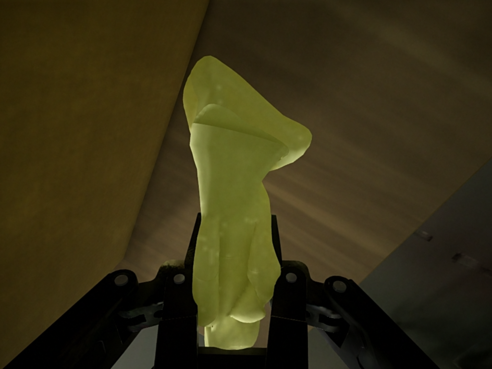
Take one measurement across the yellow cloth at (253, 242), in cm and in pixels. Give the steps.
Real size ≈ 11.8 cm
Edges: (245, 80), (258, 334)
Size in the image = √((258 - 245)² + (334 - 80)²) = 254 px
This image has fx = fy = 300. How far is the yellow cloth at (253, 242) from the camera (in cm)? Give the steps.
Depth = focal length · real size / size in the image = 300 · 11.8 / 254 = 13.9 cm
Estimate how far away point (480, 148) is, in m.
0.24
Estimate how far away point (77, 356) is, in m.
0.09
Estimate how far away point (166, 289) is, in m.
0.12
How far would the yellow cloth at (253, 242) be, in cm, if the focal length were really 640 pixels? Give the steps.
Depth = focal length · real size / size in the image = 640 · 11.8 / 254 = 29.7 cm
